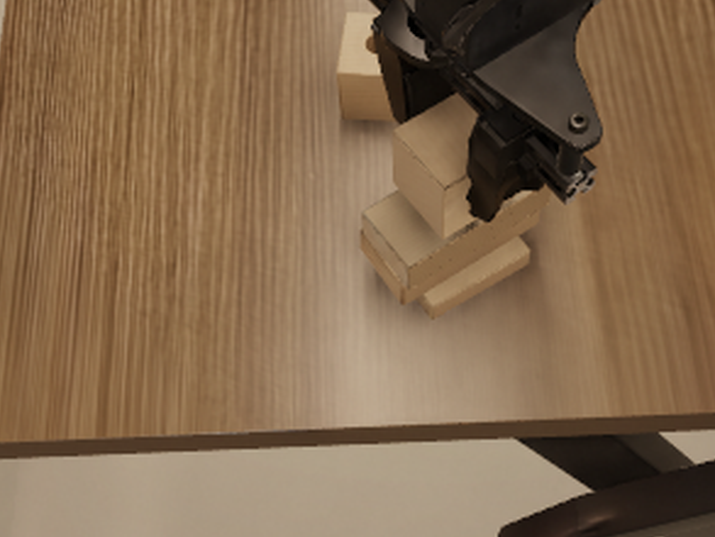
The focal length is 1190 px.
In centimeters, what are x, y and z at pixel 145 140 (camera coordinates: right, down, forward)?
(-8.7, -5.3, 48.4)

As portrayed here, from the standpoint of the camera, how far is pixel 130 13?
1.698ft

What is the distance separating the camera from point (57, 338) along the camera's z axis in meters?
0.441

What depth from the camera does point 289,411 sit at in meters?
0.423

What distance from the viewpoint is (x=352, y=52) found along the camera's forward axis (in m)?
0.463

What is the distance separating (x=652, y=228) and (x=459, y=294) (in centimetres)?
7.9

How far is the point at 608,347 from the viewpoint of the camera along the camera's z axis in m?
0.430

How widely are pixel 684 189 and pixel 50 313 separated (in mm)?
245

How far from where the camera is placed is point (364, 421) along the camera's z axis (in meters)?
0.420

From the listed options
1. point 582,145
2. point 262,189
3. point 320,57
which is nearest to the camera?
point 582,145

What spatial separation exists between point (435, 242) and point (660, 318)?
0.296 ft

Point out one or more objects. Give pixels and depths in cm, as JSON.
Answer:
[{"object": "flat wooden square", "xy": [438, 299], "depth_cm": 43.2}]

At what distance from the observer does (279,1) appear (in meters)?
0.516

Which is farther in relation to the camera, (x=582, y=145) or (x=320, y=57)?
(x=320, y=57)

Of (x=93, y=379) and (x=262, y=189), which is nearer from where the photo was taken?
(x=93, y=379)

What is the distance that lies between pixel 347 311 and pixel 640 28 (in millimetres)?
174

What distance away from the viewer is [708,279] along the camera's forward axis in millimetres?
442

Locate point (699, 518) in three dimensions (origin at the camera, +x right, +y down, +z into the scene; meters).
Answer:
(0.127, 0.094, 0.454)
